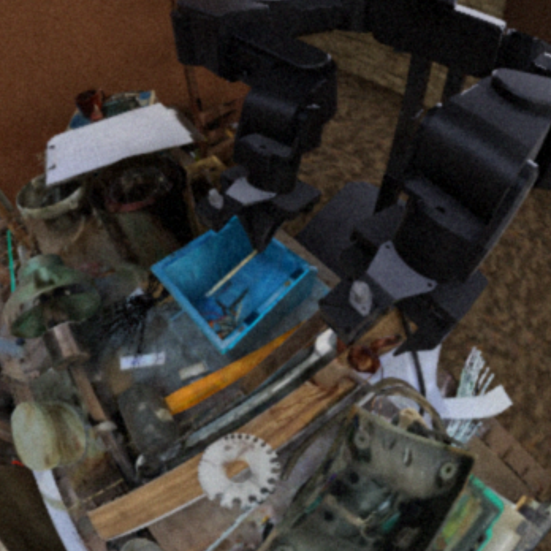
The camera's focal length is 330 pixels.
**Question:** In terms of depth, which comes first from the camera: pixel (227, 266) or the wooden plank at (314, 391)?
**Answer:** The wooden plank at (314, 391).

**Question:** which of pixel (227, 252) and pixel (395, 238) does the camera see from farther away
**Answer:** It would be pixel (227, 252).

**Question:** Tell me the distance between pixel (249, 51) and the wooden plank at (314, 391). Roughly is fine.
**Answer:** Straight line: 39 cm.

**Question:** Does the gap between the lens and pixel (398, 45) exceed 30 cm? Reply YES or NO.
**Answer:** YES

